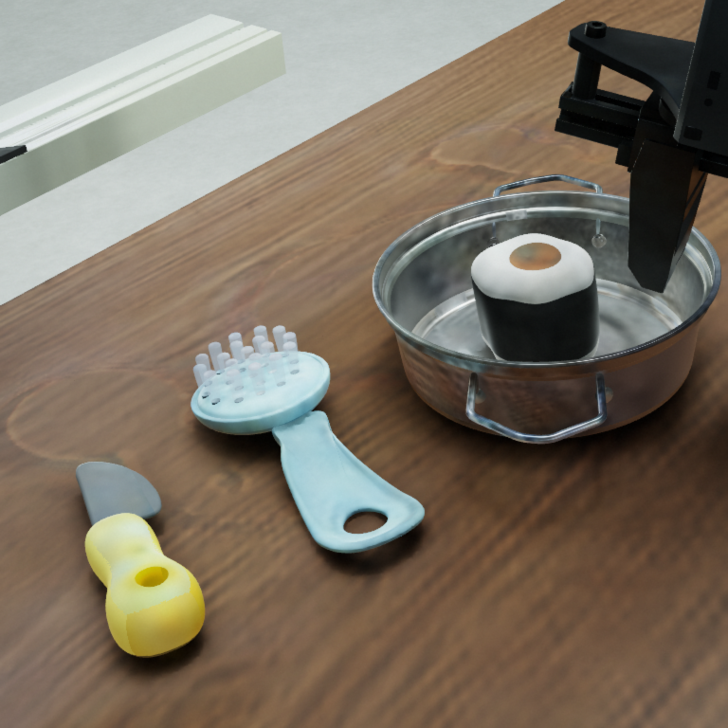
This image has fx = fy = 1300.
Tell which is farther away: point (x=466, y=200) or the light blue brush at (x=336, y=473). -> point (x=466, y=200)
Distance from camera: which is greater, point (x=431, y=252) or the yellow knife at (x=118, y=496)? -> point (x=431, y=252)
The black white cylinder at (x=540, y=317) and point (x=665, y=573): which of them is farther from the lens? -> the black white cylinder at (x=540, y=317)
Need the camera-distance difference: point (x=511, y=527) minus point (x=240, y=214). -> -0.166 m
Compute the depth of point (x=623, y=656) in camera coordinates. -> 0.299 m
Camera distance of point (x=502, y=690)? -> 0.294 m
